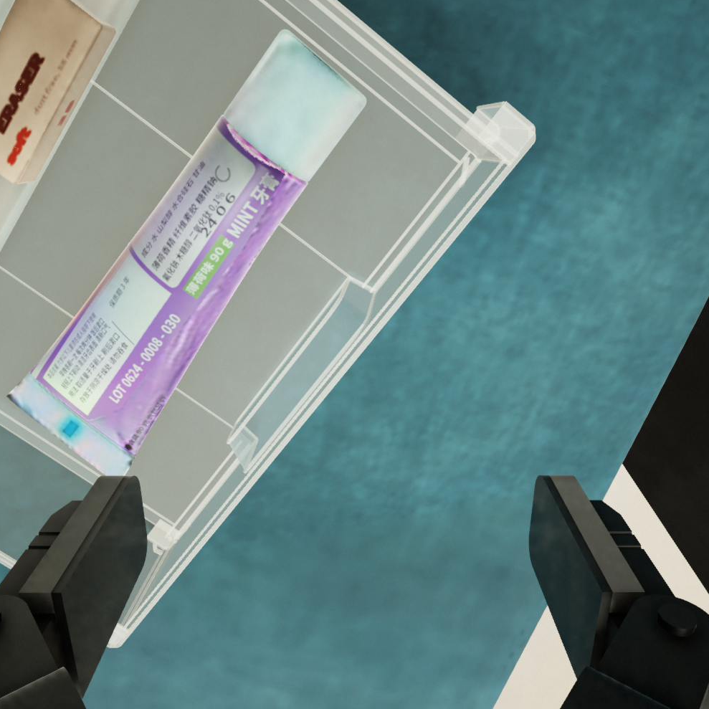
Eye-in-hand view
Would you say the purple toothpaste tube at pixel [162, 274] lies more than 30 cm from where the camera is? No
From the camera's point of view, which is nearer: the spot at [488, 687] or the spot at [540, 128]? The spot at [540, 128]
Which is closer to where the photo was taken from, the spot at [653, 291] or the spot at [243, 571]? The spot at [653, 291]
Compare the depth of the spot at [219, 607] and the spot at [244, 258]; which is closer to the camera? The spot at [244, 258]
